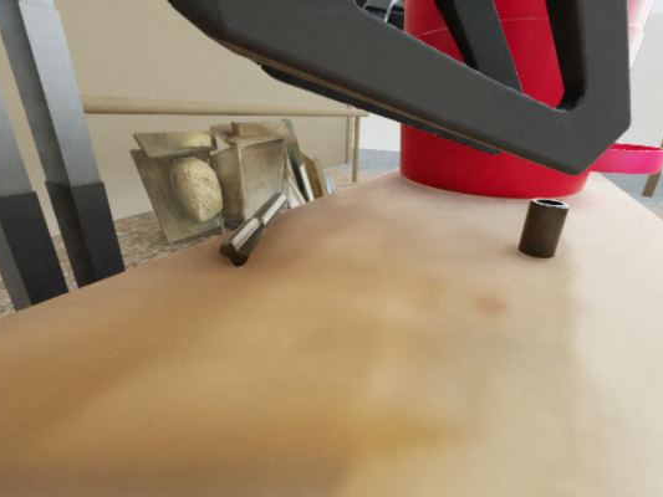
Give me the depth of the small dark metal bushing seen at (554, 213).
8.4 centimetres
I need to know: is the spot at (37, 285) over 23 centimetres from the camera? Return a boolean.
true
Say the depth of the spot at (525, 186).
14.7 centimetres
